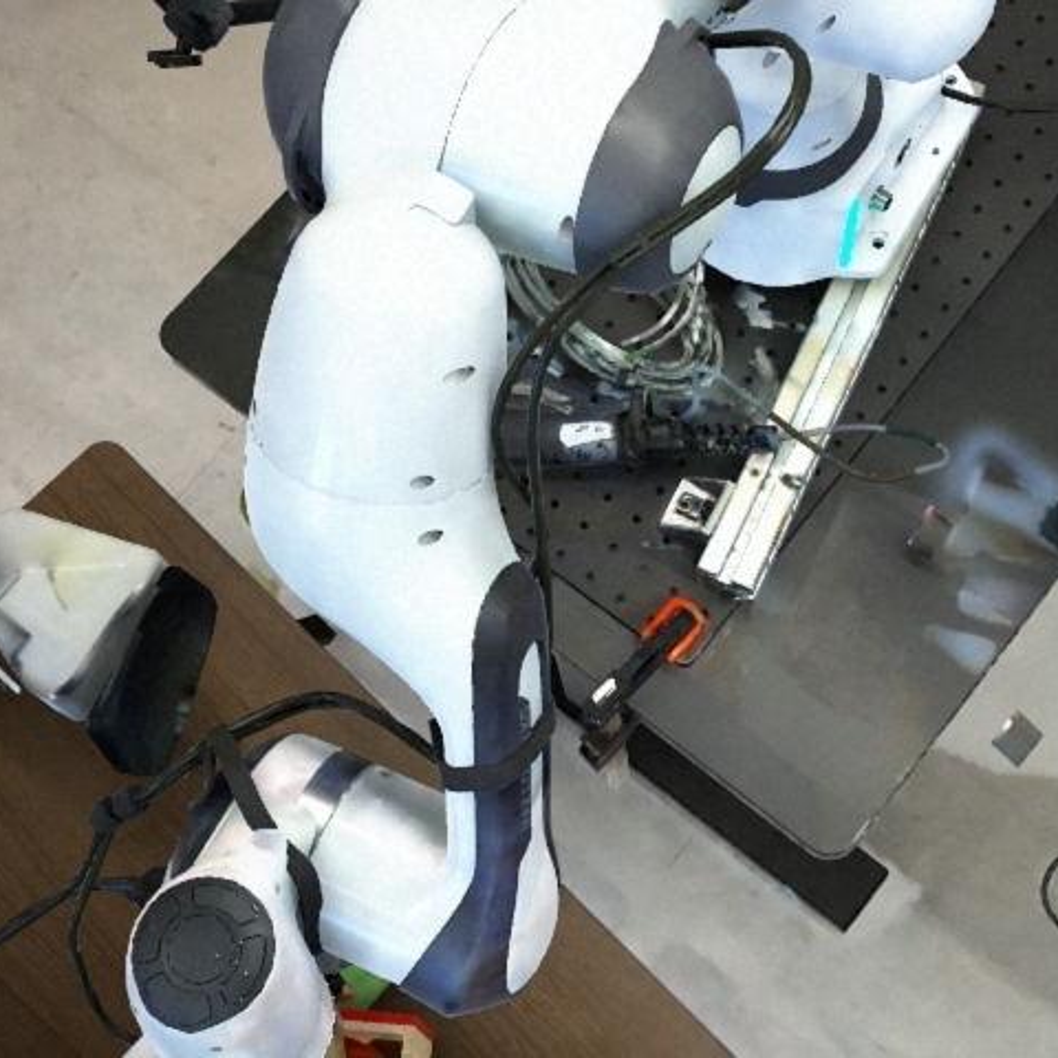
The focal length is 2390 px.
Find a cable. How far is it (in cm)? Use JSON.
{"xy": [902, 430], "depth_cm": 155.9}
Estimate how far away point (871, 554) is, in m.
1.608
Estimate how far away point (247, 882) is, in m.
1.129
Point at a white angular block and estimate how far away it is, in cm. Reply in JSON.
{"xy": [133, 657], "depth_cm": 147.9}
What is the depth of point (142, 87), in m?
2.536
